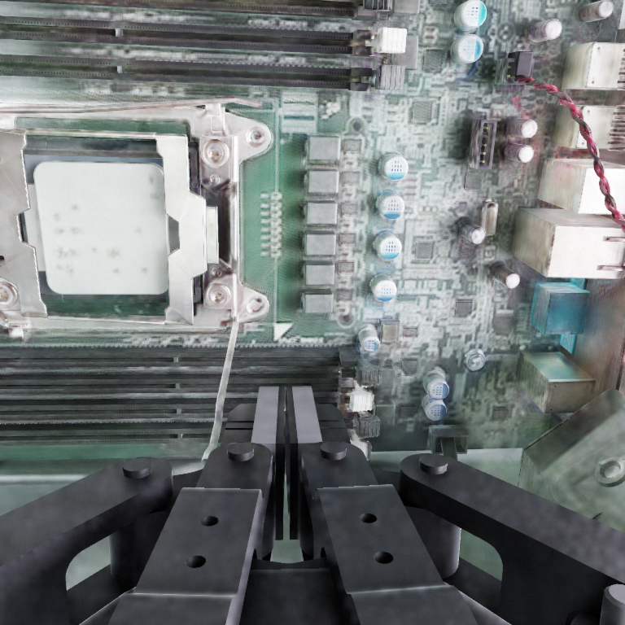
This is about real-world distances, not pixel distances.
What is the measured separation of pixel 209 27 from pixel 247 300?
0.09 metres

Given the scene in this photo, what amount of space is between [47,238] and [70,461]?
0.09 m

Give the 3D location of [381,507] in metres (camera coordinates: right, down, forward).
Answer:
(0.010, 0.028, 0.088)

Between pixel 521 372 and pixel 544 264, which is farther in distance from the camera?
pixel 521 372

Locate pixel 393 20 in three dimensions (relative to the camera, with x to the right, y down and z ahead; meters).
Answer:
(0.025, -0.089, 0.184)

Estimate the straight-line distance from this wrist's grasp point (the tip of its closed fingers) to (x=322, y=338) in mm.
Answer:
68

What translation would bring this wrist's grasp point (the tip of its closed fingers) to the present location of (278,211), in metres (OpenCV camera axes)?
(-0.004, -0.064, 0.048)

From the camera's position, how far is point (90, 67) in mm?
181

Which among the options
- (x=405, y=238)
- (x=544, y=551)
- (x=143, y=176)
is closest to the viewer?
(x=544, y=551)

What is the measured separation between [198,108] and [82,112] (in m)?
0.04

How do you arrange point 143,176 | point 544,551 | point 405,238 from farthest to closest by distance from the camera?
point 405,238 → point 143,176 → point 544,551

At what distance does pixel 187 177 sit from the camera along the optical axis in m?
0.18

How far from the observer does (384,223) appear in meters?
0.20

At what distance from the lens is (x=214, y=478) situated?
0.346 ft

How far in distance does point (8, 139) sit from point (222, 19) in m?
0.07

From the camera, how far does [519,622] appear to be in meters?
0.09

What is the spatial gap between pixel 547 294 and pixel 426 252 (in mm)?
44

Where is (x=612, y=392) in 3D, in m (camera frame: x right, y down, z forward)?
(0.097, 0.026, 0.194)

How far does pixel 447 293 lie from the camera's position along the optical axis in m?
0.22

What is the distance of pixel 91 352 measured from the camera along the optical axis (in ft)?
0.68

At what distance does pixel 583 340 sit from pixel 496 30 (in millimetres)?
108

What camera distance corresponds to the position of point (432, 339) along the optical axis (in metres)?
0.22

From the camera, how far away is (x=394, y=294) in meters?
0.21

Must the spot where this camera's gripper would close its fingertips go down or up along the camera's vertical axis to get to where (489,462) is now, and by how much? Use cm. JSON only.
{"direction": "down", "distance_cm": 2.8}

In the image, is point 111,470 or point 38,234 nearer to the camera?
point 111,470

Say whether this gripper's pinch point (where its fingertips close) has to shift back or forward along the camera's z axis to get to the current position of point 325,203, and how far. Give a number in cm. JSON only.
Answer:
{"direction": "forward", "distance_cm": 4.2}

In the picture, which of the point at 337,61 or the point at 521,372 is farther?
the point at 521,372
